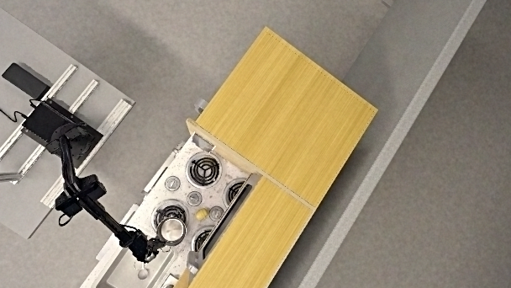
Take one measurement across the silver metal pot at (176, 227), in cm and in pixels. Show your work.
Actual size ~ 9.8 cm
Opposite edges: (163, 220), (179, 243)
Apparent size = sqrt((179 - 163)**2 + (243 - 220)**2) = 28 px
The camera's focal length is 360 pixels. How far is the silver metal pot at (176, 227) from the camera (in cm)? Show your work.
Depth = focal length * actual size / apparent size = 360 * 9.8 / 28 = 126.0 cm
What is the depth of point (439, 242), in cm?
208.7
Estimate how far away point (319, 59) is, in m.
2.081
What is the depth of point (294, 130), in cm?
91.9
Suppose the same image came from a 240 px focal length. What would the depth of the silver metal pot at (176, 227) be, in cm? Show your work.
Depth = focal length * actual size / apparent size = 240 * 9.8 / 28 = 84.0 cm
